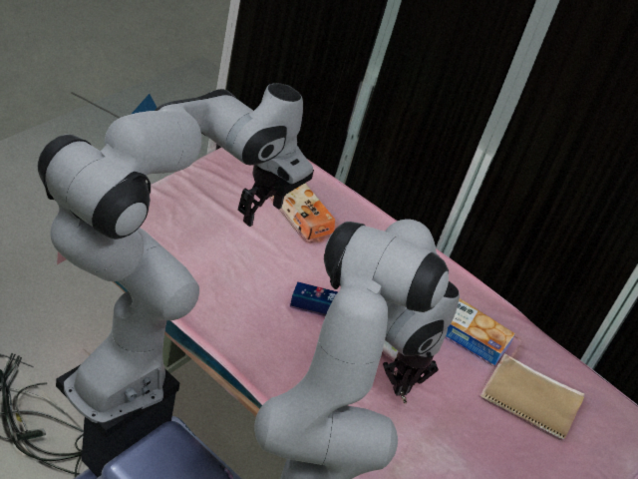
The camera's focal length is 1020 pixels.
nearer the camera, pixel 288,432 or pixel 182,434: Pixel 288,432.
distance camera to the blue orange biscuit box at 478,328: 2.53 m.
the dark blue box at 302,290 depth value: 2.52 m.
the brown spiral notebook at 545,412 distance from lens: 2.43 m.
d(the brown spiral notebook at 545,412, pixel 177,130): 1.18 m.
